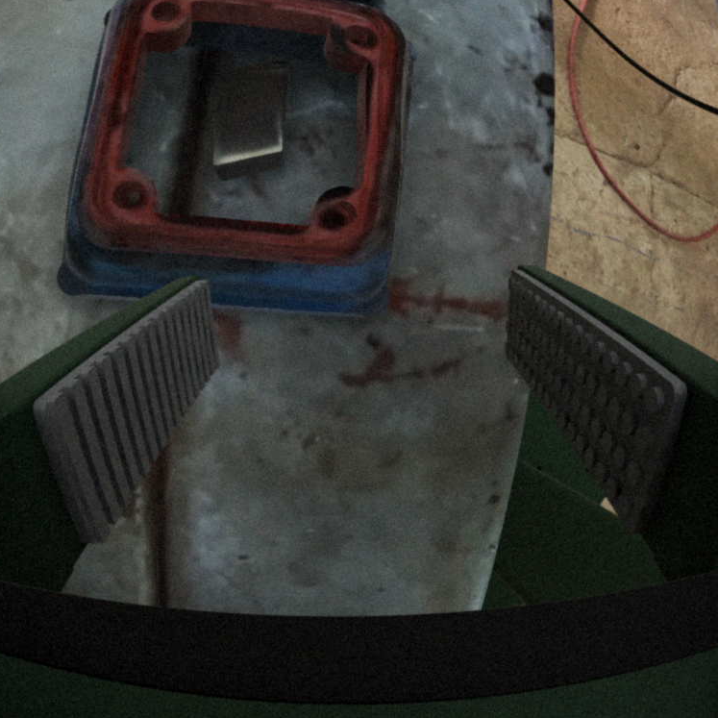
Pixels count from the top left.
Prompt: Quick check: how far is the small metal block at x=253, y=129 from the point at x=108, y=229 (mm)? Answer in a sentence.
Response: The Euclidean distance from the small metal block at x=253, y=129 to the point at x=108, y=229 measures 77 mm.

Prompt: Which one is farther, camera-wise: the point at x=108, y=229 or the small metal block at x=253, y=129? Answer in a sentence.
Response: When the point at x=108, y=229 and the small metal block at x=253, y=129 are compared by camera distance, the farther is the small metal block at x=253, y=129.

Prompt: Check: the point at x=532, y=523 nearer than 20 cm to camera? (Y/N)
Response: N

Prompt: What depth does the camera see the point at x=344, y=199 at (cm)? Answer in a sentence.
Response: In this image, the depth of the point at x=344, y=199 is roughly 15.8 cm.

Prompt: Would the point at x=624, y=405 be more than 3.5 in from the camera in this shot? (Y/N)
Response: N

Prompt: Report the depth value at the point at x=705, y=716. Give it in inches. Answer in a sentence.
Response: Along the camera's viewing axis, the point at x=705, y=716 is 0.5 in out.

